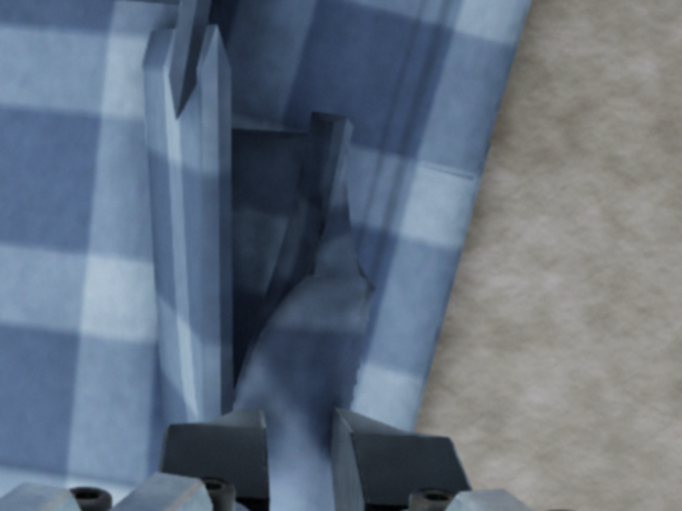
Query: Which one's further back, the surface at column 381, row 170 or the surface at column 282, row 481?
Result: the surface at column 381, row 170
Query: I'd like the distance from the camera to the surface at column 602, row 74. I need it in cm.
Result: approximately 30.5 centimetres
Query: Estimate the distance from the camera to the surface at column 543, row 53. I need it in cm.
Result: approximately 30.4 centimetres
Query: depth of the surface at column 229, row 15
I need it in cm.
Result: approximately 29.4 centimetres
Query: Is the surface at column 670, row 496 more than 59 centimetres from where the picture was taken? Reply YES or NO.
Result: NO
